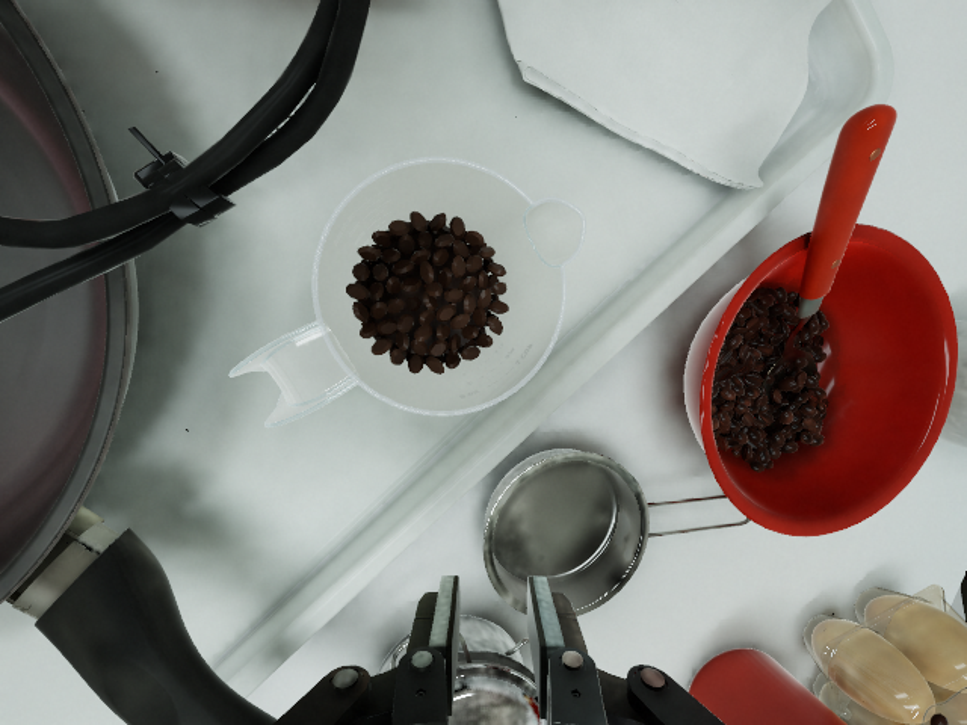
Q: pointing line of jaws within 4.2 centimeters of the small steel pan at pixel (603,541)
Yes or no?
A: No.
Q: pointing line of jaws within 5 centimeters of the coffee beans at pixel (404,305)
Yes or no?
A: No.
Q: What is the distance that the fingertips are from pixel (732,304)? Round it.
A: The gap is 17 centimeters.
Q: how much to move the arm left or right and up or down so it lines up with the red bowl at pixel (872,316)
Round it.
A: The offset is 23 centimeters to the right and 11 centimeters up.
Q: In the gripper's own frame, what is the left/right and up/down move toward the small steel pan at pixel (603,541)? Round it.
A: The sideways and vertical offset from the gripper's axis to the small steel pan at pixel (603,541) is 7 centimeters to the right and 3 centimeters down.
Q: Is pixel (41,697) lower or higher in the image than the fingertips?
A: Pixel (41,697) is lower in the image.
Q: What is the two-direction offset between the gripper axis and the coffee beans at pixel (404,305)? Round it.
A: The in-plane displacement from the gripper axis to the coffee beans at pixel (404,305) amounts to 4 centimeters to the left and 11 centimeters up.
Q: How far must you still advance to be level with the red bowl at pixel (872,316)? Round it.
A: 10 centimeters in the pointing direction.
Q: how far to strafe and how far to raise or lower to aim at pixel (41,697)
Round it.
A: Move 22 centimeters to the left and 8 centimeters down to align with pixel (41,697).
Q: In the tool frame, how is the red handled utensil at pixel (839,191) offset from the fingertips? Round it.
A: Using the gripper's own axes, the move from the fingertips to the red handled utensil at pixel (839,191) is 14 centimeters to the right, 16 centimeters up and 3 centimeters forward.
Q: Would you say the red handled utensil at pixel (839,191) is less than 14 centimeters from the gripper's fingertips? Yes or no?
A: No.
